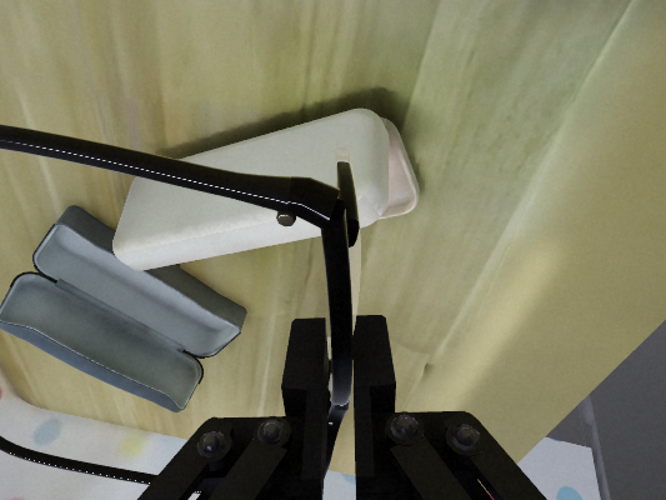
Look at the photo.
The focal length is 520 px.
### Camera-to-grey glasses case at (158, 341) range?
about 43.8 centimeters

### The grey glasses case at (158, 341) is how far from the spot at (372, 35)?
about 30.5 centimeters

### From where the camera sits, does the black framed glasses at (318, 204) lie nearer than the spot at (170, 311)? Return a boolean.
true

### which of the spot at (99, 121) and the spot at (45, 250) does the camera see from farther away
the spot at (45, 250)

